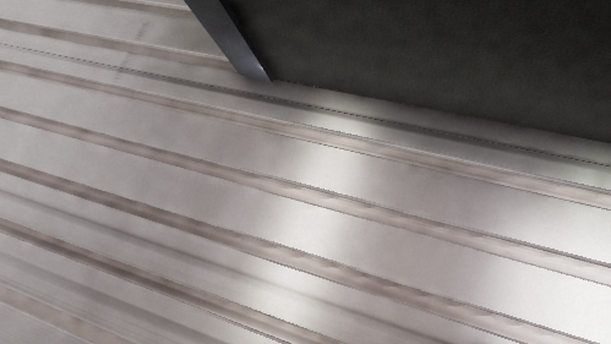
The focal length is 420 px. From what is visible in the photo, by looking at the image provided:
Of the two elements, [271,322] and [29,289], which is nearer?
[271,322]

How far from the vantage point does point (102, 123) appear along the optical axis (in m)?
0.326

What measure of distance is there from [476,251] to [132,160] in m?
0.238

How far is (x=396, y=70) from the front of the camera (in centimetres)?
23.2

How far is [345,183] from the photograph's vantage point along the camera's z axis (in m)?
0.260

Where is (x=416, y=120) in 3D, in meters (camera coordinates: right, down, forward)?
(0.071, -0.033, 0.262)

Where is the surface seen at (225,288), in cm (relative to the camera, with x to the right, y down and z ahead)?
(-4.8, 7.0, 25.8)

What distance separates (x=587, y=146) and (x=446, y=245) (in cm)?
10.0

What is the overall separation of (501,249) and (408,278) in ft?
0.183

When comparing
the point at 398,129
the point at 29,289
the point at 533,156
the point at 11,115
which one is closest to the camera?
the point at 533,156

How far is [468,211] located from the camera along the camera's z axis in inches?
9.27

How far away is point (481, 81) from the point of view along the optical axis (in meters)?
0.213

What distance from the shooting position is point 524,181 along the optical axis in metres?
0.240

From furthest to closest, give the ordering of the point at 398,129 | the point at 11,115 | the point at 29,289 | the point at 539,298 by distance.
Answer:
the point at 11,115 → the point at 29,289 → the point at 398,129 → the point at 539,298

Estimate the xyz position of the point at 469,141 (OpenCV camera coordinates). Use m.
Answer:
(0.100, -0.019, 0.248)

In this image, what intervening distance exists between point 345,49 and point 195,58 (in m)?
0.154

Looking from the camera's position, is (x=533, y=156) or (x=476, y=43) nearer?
(x=476, y=43)

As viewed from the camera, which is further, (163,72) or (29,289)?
(163,72)

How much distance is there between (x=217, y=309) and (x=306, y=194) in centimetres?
8.9

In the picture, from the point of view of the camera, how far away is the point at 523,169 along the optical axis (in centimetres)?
23.5

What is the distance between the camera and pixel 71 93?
345 mm

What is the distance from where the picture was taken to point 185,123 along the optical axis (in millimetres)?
307

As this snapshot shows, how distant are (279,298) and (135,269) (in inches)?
4.16
